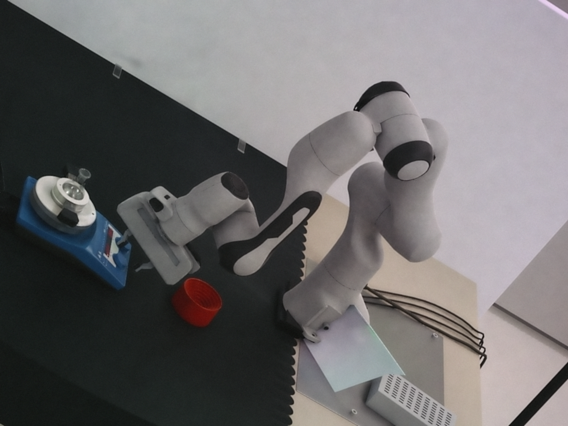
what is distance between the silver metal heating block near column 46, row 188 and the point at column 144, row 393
0.49 m.
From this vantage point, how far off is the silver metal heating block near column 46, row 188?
4.46 m.
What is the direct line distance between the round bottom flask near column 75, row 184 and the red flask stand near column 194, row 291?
0.38 m.
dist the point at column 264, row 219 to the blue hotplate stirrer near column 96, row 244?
0.70 m.
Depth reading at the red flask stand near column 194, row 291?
4.63 m.
